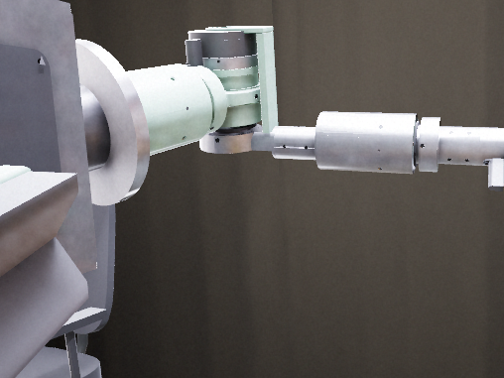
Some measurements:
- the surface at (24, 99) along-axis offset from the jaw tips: 31 centimeters.
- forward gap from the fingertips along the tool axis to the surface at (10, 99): 30 centimeters.
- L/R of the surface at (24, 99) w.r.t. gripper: Left.
